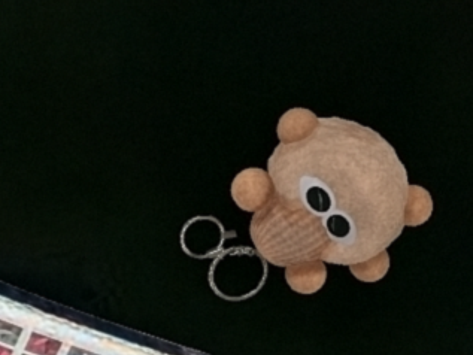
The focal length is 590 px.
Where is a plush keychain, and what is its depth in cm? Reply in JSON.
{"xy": [346, 187], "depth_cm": 23.2}
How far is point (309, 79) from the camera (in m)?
0.263
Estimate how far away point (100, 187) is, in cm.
25.5
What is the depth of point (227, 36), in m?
0.247
